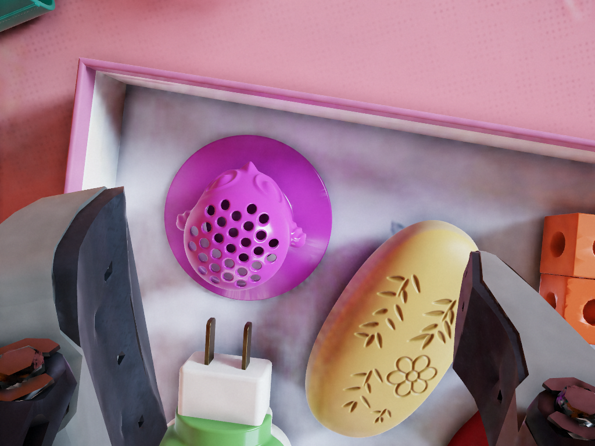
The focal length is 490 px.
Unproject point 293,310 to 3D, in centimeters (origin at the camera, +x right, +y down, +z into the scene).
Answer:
(-0.2, 3.2, 17.7)

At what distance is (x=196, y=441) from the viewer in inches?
6.12

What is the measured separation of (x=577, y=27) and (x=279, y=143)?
0.347 ft

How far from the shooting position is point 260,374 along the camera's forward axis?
159 millimetres

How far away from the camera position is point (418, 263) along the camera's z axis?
0.147m

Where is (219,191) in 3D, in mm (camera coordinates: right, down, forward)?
(-21, -8, 133)

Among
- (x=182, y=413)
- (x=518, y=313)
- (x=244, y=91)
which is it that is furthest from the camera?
(x=182, y=413)

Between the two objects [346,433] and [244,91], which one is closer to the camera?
[244,91]

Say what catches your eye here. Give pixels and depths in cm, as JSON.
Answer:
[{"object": "beige oval engraved case", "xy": [414, 334], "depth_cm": 15.0}]

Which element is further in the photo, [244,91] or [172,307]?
[172,307]

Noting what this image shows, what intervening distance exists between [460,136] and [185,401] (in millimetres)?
124

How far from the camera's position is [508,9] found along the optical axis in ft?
0.529

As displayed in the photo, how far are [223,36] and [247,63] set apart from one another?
0.038 ft

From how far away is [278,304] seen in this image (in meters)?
0.176

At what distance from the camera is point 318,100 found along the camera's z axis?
0.444 feet

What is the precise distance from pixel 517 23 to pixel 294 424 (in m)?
0.162

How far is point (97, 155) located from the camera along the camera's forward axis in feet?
0.500

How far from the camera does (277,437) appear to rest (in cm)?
16.7
